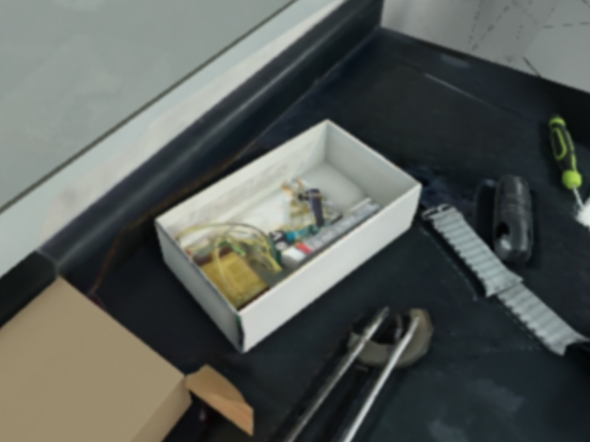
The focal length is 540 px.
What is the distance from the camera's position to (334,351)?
0.36 meters

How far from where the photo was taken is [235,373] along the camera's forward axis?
353 mm

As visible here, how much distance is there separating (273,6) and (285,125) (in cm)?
11.0

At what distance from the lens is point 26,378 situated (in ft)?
1.00

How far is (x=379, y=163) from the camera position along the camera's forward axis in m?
0.41

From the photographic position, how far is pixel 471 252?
0.41 m

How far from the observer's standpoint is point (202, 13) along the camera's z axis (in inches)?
14.97

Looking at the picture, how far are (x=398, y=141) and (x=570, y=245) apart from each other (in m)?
0.16

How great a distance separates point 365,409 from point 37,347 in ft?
0.63

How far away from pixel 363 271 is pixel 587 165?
0.761 ft

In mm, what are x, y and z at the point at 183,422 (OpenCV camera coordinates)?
(-68, 117, 333)

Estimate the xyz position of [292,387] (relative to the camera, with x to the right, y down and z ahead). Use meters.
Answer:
(-0.003, 0.100, 0.349)

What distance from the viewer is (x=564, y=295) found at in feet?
1.30

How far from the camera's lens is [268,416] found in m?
0.34
